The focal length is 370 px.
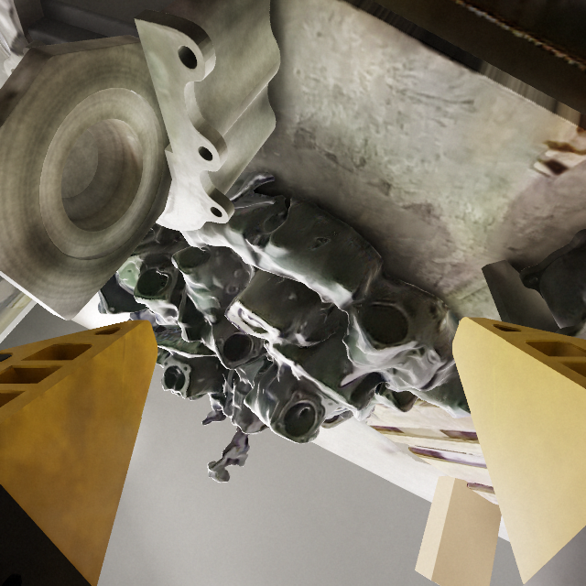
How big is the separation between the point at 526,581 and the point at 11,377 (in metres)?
0.124

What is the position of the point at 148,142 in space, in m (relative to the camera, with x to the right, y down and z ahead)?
(-0.112, -0.117, 0.284)

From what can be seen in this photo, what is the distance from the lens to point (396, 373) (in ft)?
1.832

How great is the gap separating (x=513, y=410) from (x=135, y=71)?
27.1cm

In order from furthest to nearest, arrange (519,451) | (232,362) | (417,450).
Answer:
(417,450) > (232,362) > (519,451)

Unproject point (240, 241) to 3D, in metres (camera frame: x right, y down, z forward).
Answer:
(-0.066, -0.065, 0.460)

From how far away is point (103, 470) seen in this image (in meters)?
0.088

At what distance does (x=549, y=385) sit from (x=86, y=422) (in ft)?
0.326

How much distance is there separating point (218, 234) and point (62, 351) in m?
0.394

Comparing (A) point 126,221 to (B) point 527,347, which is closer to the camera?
(B) point 527,347

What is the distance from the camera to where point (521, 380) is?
0.085 m

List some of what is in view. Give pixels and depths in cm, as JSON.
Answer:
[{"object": "dark metal casting", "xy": [354, 263], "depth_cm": 46.4}, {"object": "dark green housing", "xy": [309, 390], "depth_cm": 53.4}]

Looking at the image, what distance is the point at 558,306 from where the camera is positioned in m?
0.329

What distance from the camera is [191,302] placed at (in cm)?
64.8

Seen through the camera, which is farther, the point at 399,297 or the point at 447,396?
the point at 447,396

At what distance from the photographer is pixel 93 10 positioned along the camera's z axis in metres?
0.248

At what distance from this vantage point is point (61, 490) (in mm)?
73

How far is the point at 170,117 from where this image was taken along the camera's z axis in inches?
10.41
